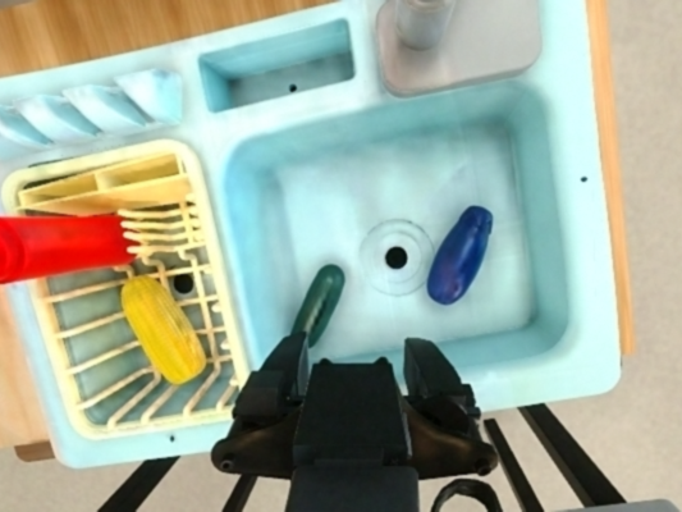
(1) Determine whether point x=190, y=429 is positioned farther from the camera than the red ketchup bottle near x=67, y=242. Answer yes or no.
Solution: yes
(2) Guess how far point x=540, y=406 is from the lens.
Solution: approximately 59.6cm
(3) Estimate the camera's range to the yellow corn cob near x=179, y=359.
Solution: approximately 26.4cm
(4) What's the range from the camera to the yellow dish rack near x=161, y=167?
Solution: approximately 24.3cm
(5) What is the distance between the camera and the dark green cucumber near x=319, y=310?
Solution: approximately 26.0cm
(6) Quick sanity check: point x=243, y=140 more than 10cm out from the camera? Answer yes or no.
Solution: yes
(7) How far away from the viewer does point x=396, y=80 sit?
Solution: approximately 19.4cm
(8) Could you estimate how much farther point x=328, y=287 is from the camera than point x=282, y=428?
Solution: approximately 13.4cm
